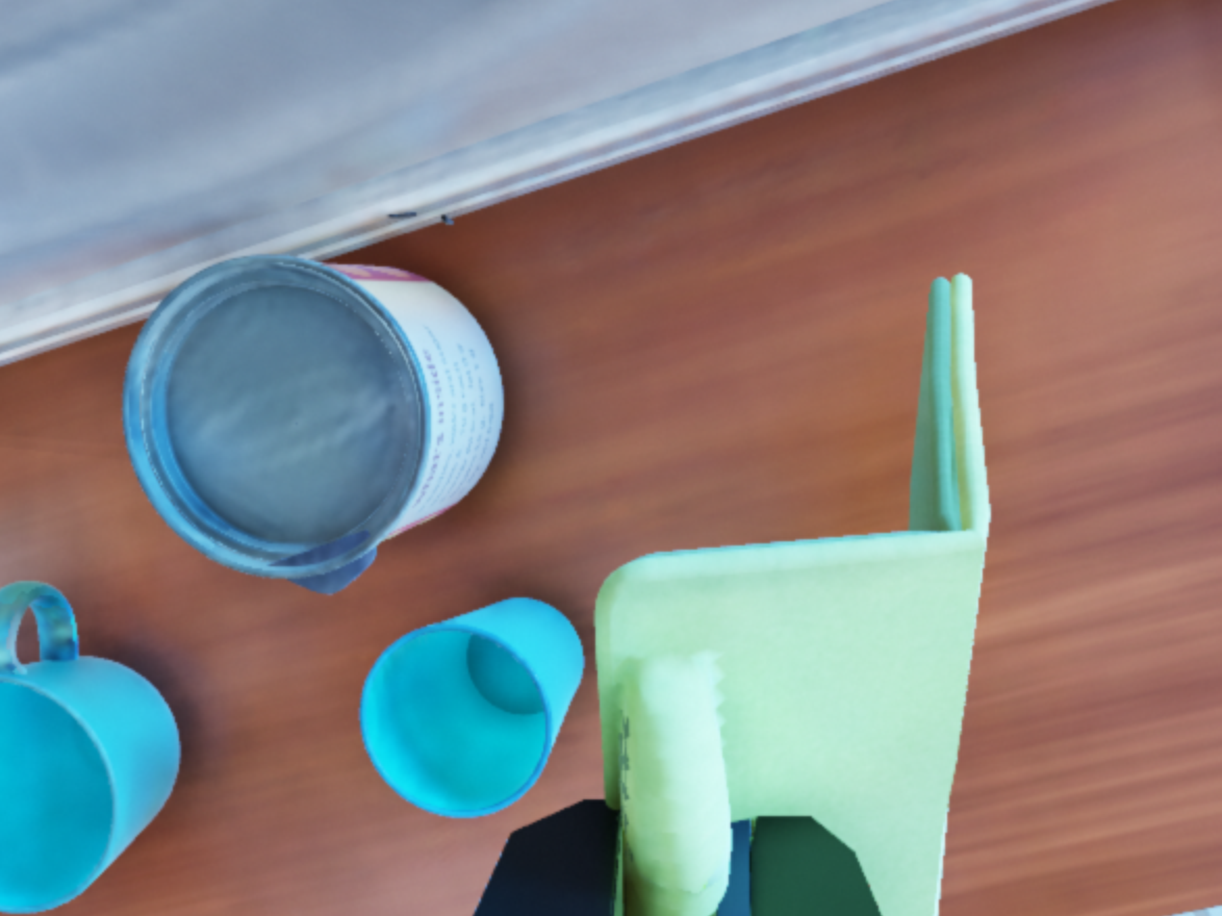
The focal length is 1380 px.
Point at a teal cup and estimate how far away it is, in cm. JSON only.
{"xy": [477, 721], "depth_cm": 32.6}
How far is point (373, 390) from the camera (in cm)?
28.1
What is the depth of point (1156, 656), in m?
0.31
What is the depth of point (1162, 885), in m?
0.32
